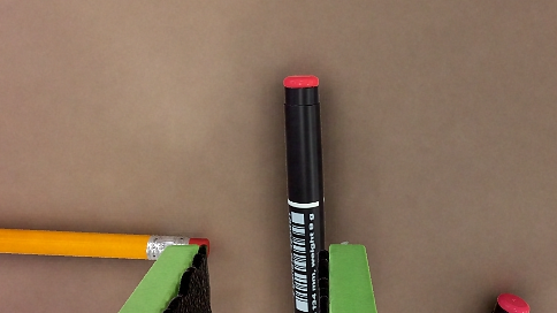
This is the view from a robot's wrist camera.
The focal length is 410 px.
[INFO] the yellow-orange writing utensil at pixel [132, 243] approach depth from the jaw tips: 3.1 centimetres.
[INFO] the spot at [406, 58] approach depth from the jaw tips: 3.9 centimetres.
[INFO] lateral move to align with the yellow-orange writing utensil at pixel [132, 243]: 4.4 centimetres left.
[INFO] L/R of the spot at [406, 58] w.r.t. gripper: Right.
